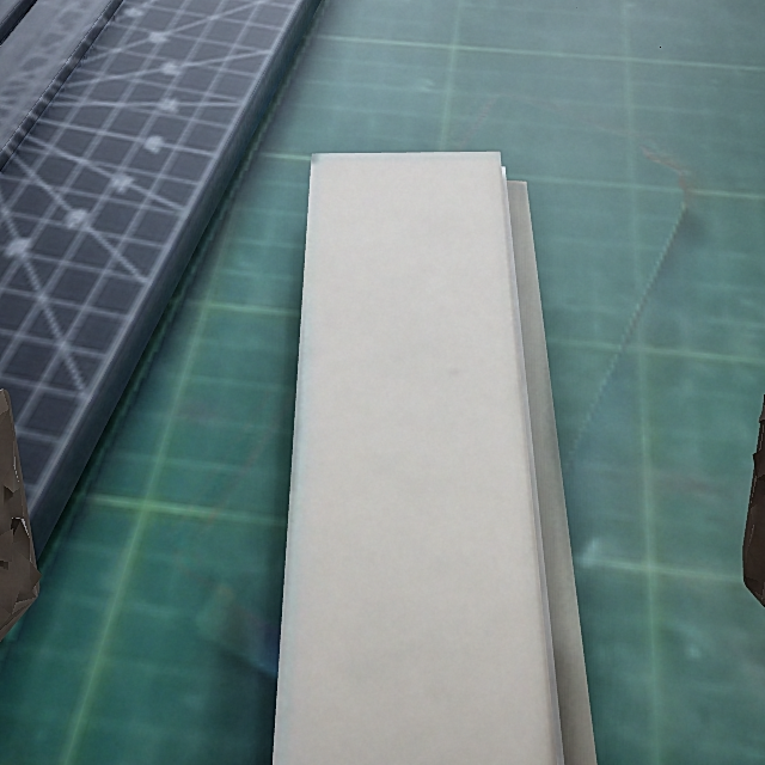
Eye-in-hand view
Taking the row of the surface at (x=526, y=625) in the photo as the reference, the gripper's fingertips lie above it.
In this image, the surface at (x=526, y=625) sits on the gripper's right.
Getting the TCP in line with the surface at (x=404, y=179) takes 0 cm to the right and 3 cm up.
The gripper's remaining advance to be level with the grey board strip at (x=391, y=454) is 5 cm.
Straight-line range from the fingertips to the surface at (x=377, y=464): 5 cm.
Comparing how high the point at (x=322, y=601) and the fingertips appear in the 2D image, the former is lower.
